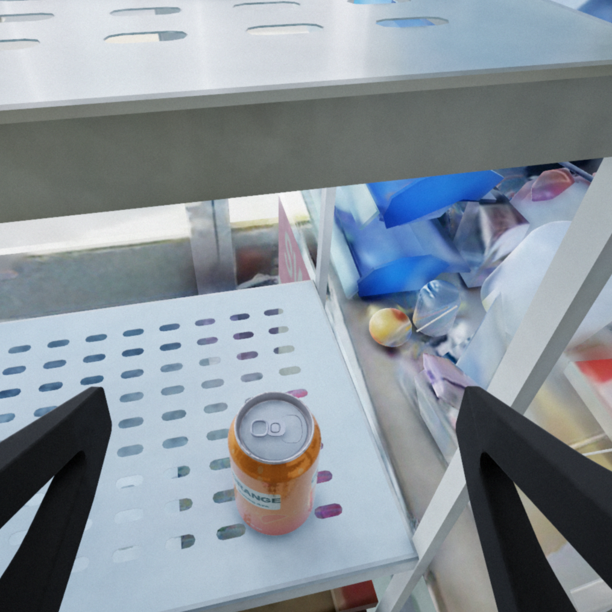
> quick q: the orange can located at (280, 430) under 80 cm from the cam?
yes
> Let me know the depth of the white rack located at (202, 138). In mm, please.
104
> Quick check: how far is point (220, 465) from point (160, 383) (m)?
0.164
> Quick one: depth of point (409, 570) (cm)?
39.3
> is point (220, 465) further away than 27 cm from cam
yes
